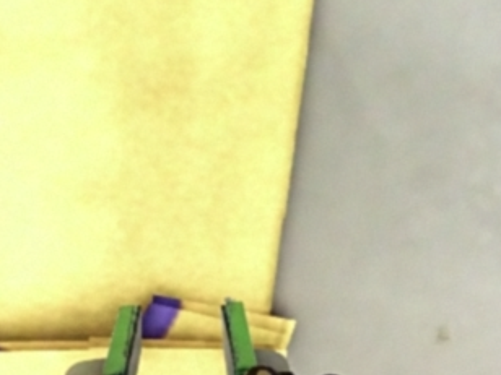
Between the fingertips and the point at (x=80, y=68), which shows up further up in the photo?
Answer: the point at (x=80, y=68)
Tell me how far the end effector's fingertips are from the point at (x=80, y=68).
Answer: 118mm
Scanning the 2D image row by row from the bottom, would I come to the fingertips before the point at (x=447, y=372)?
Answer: no
